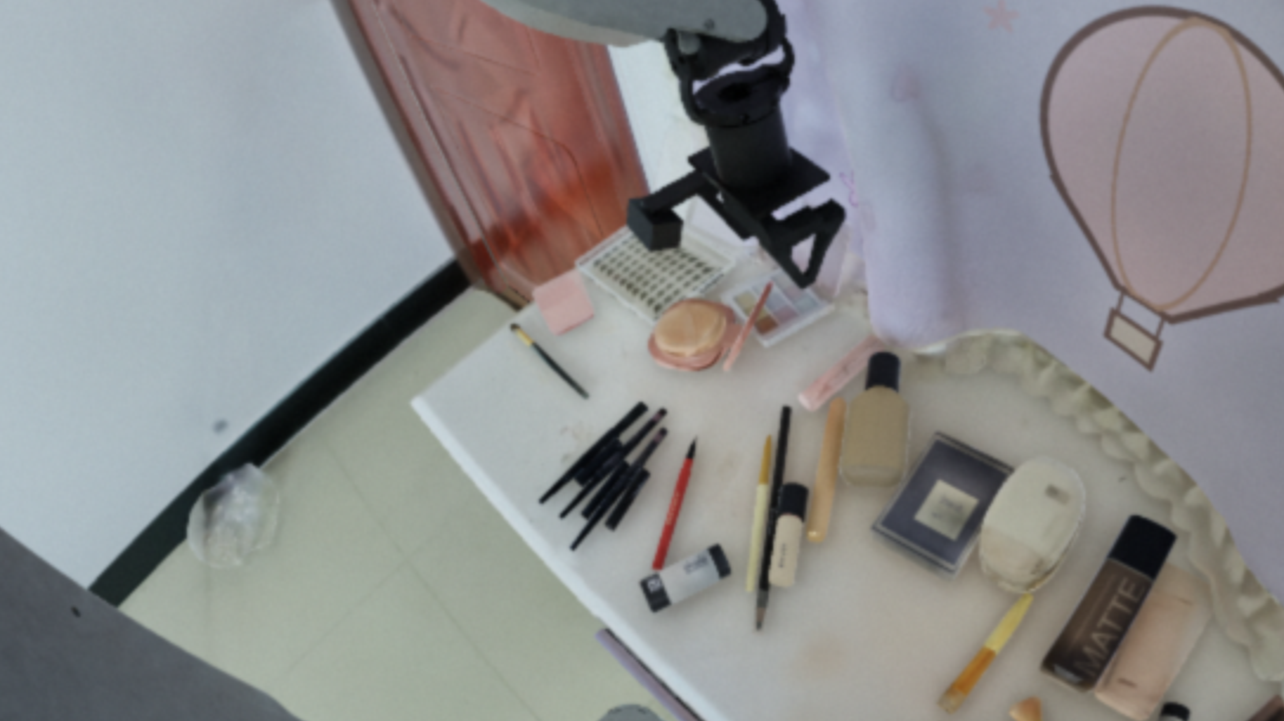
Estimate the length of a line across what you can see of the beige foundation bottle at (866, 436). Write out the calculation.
Physical size ≈ 4.6 cm
Edge pixels: (844, 434), (907, 440)
Size in pixels = √((907 - 844)² + (440 - 434)²) = 63 px
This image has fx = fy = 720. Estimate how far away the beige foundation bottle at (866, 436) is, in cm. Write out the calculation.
Distance = focal length × physical size / size in pixels = 720 × 4.6 / 63 = 52.6 cm
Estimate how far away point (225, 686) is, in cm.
22.1
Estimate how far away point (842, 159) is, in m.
0.570
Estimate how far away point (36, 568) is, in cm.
14.9
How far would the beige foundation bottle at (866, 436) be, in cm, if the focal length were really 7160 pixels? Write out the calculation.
Distance = focal length × physical size / size in pixels = 7160 × 4.6 / 63 = 522.8 cm
